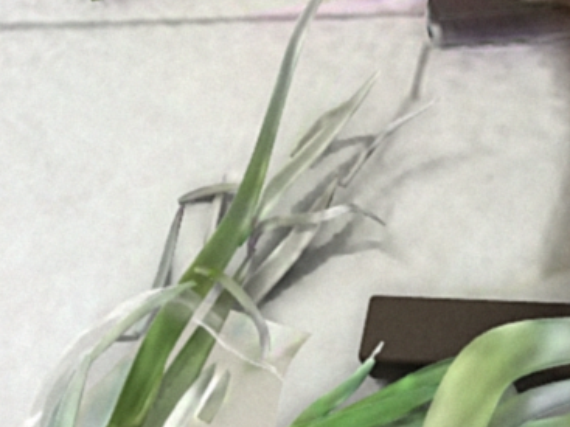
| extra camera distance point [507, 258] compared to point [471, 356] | 258mm. |
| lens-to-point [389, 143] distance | 478mm. |
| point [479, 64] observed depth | 488mm. |
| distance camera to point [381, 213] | 453mm. |
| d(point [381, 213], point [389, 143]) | 46mm. |
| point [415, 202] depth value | 450mm. |
